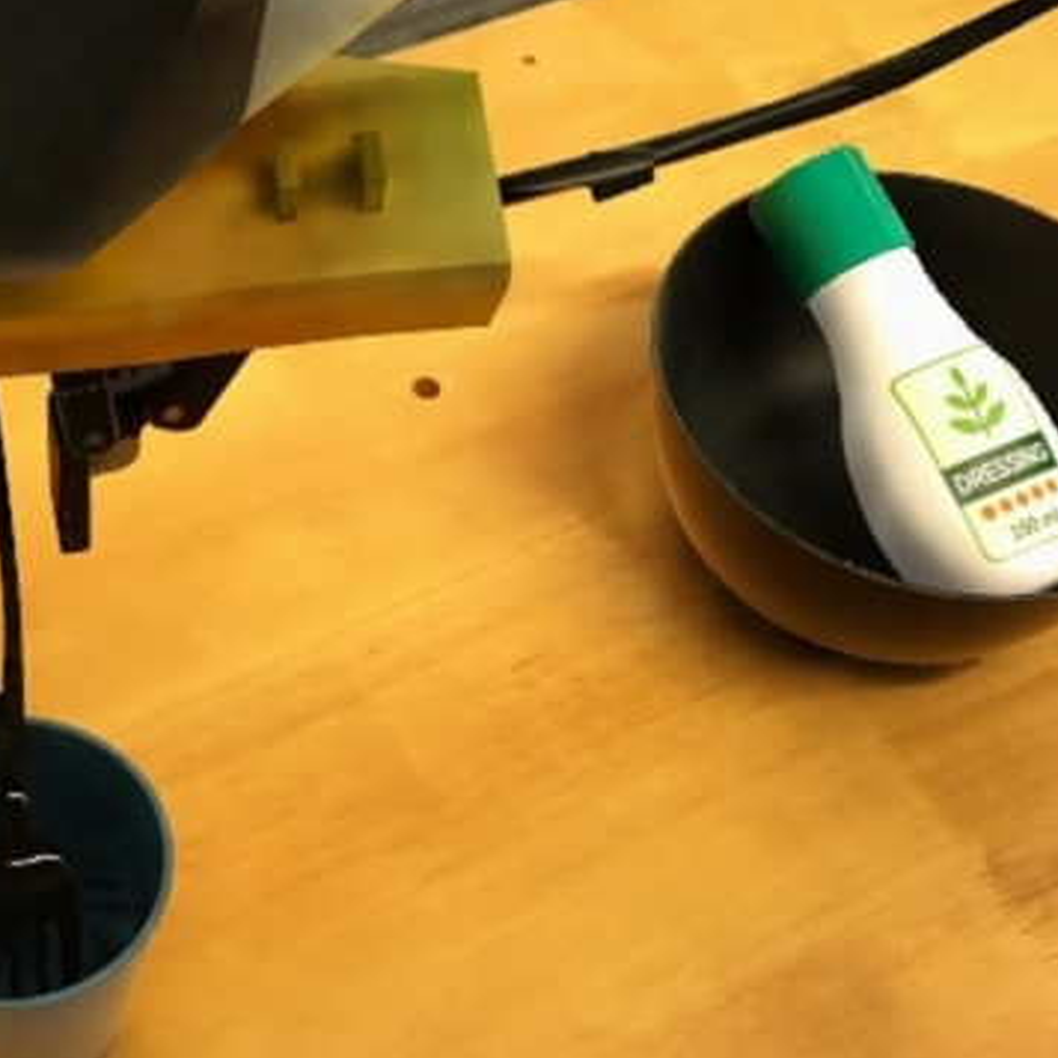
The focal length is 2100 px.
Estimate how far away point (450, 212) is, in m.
0.32
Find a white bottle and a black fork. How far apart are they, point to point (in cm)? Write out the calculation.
White bottle: at (916, 456), depth ≈ 61.4 cm
Black fork: at (16, 896), depth ≈ 50.9 cm
Gap across the image ≈ 27.6 cm
Depth gap = 61.4 − 50.9 = 10.5 cm
Distance = √(gap across the image² + depth gap²) = √(27.6² + 10.5²) = 29.5 cm
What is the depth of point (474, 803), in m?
0.61
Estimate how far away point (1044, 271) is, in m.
0.68
